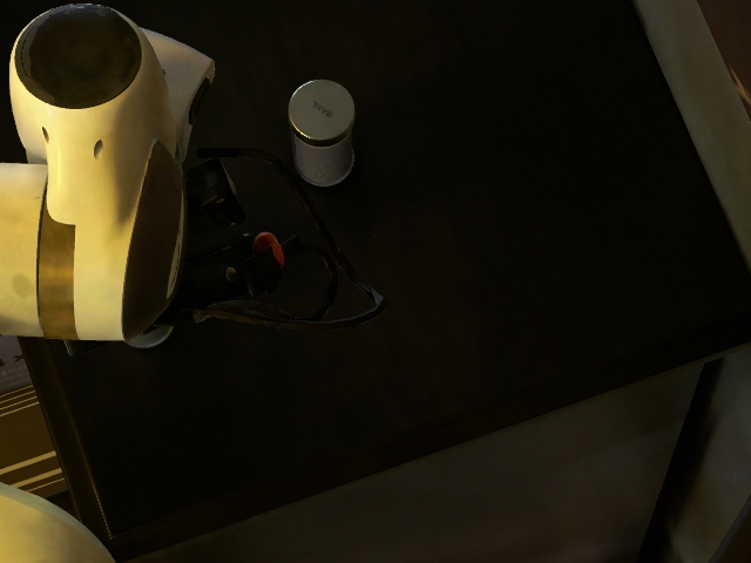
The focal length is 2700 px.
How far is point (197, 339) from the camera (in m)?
1.86
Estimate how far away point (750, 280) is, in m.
1.87
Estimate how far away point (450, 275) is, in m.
1.88
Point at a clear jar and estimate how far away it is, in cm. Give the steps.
Location: (323, 175)
Edges: (293, 159), (355, 154)
Span in the image = √((355 - 293)² + (159 - 154)²) = 62 px
Actual span ≈ 4.3 cm
Distance = focal length × actual span / span in the image = 2700 × 4.3 / 62 = 187.3 cm
